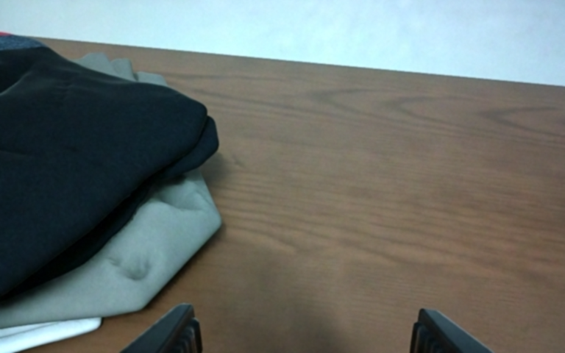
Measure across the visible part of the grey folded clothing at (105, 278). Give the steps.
Real size ≈ 12.2 cm
Edges: (48, 322), (211, 197)
Size in the image = √((211 - 48)² + (322 - 197)²) = 205 px
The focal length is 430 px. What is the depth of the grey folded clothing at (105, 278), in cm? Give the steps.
Depth = focal length × real size / size in the image = 430 × 12.2 / 205 = 25.6 cm
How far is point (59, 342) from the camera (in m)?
0.251
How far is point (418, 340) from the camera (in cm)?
8.6
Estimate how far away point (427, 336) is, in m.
0.083
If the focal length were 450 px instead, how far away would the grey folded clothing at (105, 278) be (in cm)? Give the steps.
Depth = focal length × real size / size in the image = 450 × 12.2 / 205 = 26.8 cm
